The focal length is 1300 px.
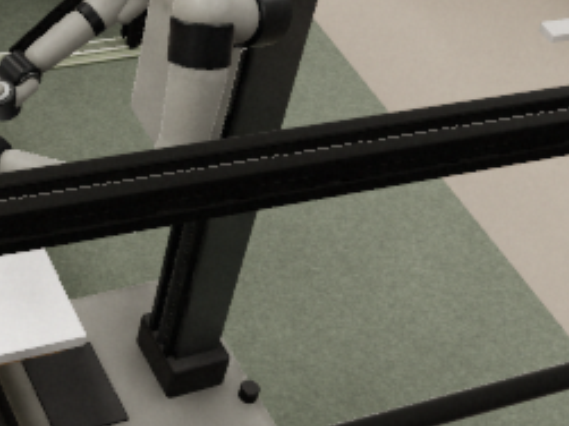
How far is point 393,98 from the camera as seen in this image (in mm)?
3771

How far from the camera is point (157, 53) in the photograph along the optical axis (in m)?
2.016

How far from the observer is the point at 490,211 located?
350.2cm

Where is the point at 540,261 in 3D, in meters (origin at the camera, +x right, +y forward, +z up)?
(0.640, 3.404, -0.120)

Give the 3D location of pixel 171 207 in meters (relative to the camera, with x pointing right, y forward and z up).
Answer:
(-0.078, 0.898, 0.004)

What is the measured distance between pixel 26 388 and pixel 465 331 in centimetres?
113.3

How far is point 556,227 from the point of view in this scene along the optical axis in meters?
3.514

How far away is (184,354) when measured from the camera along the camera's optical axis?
2.531m

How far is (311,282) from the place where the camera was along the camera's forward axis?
316.3 cm

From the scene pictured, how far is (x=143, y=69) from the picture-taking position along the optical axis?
207.2 centimetres

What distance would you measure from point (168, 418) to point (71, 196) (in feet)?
5.710

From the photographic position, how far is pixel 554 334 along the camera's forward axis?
3221mm

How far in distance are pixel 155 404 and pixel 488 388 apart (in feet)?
5.985

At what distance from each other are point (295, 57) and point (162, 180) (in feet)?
4.044

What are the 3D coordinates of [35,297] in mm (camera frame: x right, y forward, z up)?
(-391, 2024, -135)

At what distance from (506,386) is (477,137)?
25.3cm

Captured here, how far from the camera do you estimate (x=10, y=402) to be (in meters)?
2.529
